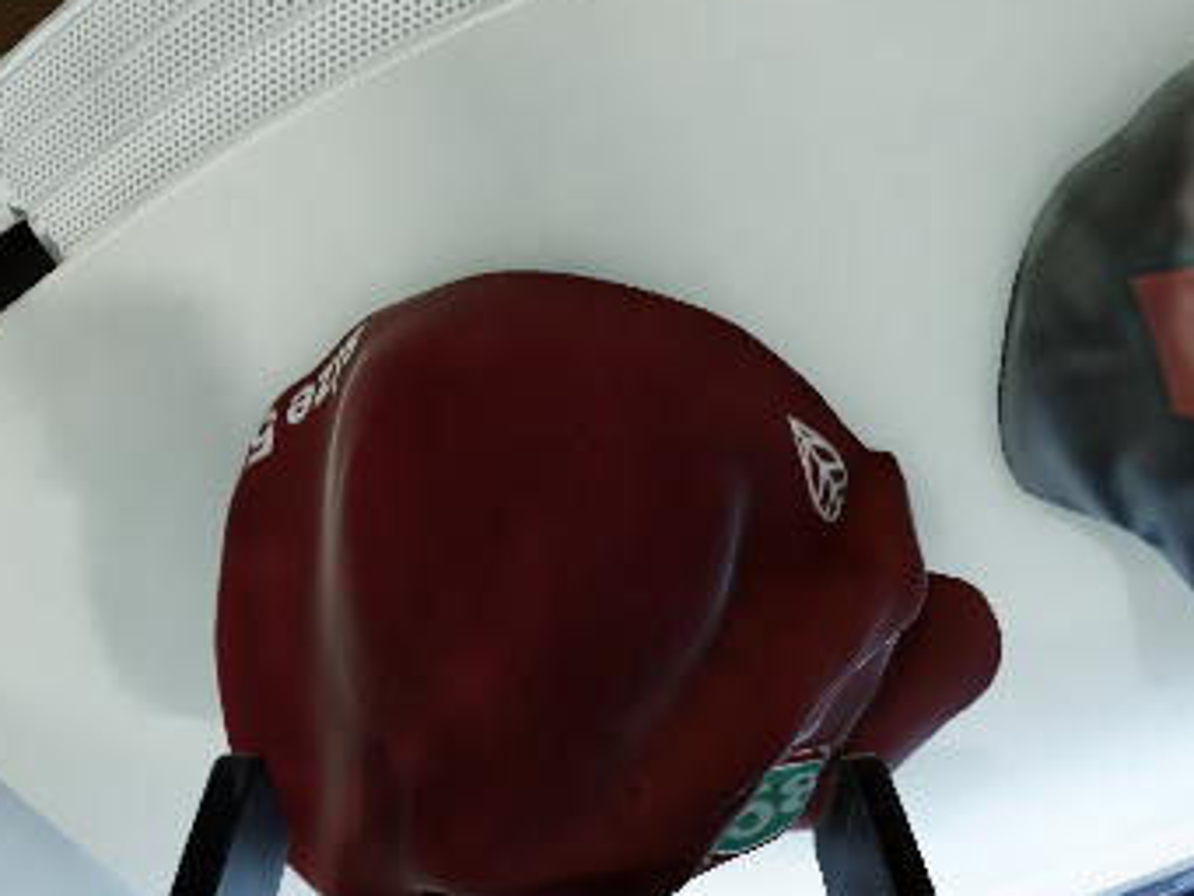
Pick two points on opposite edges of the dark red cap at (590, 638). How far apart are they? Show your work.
Actual size ≈ 13.2 cm
Edges: (418, 294), (707, 871)
Apparent size = √((707 - 418)² + (871 - 294)²) = 645 px
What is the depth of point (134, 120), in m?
0.304
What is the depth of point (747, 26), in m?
0.143
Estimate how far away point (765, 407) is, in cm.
18.7
